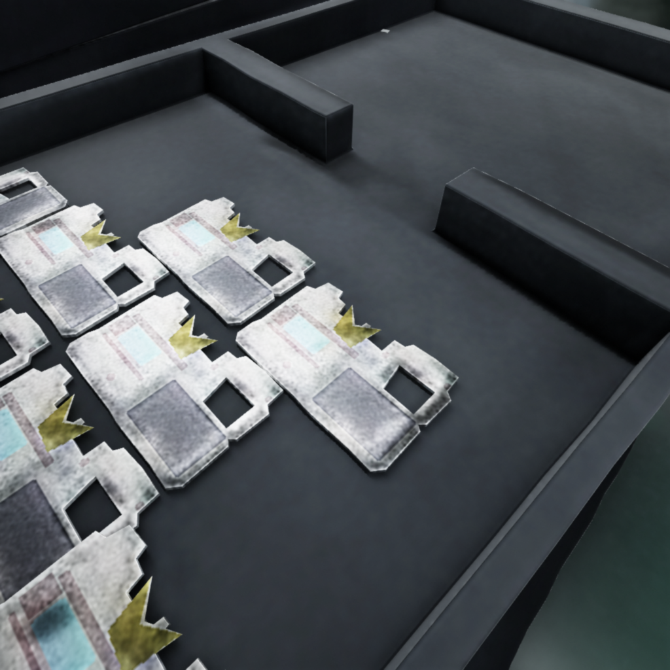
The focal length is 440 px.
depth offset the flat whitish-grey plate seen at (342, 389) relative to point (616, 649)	-1.4 in
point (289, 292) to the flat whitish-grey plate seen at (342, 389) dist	1.9 in
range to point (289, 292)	6.7 in
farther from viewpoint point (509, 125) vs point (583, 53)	point (583, 53)
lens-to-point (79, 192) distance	8.1 in
